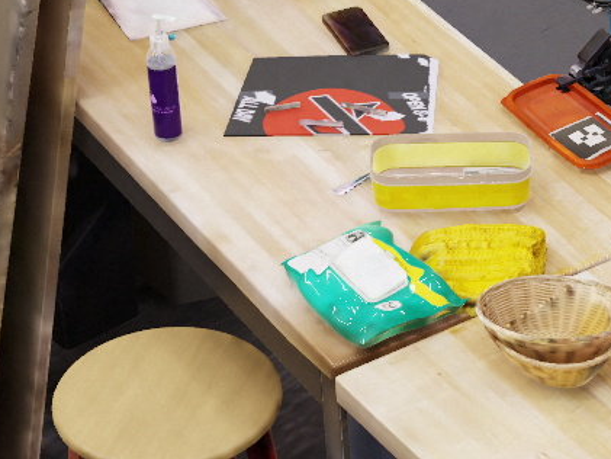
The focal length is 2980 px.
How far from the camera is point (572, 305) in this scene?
4044mm

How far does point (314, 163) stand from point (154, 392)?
42.1 cm

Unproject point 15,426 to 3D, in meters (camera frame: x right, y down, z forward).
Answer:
(-0.482, 0.327, 4.968)

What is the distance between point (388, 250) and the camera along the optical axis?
4172 millimetres

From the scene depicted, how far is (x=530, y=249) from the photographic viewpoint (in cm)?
415.7

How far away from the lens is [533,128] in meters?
4.460

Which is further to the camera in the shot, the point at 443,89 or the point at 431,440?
the point at 443,89

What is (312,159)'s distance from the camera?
445.8cm

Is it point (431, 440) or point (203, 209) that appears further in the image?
point (203, 209)

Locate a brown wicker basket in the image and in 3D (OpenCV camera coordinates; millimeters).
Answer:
[558,311], at (343, 111, 4049)

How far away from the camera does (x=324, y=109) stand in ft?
14.950

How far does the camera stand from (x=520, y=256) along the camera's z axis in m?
4.147

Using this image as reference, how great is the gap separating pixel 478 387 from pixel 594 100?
681 mm

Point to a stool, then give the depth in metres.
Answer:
(227, 403), 4.453 metres

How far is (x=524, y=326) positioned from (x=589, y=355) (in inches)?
5.55

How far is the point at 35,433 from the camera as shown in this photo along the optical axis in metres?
4.925

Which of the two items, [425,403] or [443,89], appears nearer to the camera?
[425,403]

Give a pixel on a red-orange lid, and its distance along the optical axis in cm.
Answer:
(566, 114), 449.4 cm

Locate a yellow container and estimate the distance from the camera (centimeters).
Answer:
(412, 169), 439.7 centimeters

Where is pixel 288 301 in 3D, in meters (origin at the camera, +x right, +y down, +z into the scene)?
(-0.024, 0.100, 4.171)

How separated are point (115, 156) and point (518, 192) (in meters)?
0.655
